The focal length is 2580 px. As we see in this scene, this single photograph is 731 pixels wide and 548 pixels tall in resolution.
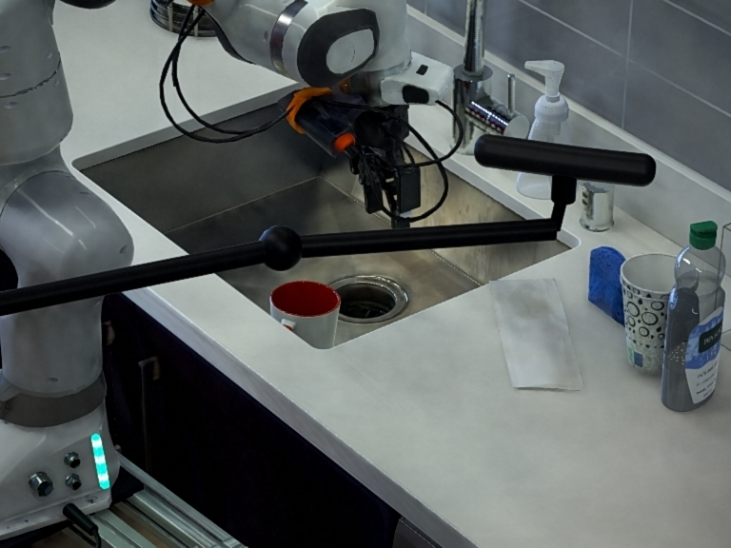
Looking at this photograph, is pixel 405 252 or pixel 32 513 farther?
pixel 405 252

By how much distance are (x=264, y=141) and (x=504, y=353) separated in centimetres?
70.9

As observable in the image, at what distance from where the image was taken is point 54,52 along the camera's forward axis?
2612mm

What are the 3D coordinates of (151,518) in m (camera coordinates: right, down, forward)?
(-0.241, 0.277, 2.909)

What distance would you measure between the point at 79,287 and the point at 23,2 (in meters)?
0.349

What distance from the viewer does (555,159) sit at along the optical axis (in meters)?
2.444

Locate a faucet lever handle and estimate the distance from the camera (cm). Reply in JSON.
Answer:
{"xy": [500, 117], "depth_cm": 333.5}

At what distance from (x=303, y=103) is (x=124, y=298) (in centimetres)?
39.8

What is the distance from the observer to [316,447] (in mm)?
2931

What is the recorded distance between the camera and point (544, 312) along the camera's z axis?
309.0 cm

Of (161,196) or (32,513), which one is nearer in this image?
(32,513)

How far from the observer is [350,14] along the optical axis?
2.851 metres

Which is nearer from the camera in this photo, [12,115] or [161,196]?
[12,115]

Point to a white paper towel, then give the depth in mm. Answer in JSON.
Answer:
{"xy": [541, 353], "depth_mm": 3014}

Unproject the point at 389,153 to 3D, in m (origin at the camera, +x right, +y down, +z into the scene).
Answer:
(0.028, -0.139, 2.986)

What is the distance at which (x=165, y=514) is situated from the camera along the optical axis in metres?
2.874

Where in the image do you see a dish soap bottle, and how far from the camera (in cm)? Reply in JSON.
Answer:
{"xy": [685, 322], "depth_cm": 285.1}

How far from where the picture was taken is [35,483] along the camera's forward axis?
281.8 centimetres

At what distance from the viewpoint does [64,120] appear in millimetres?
2650

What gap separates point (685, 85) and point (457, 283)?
0.480 m
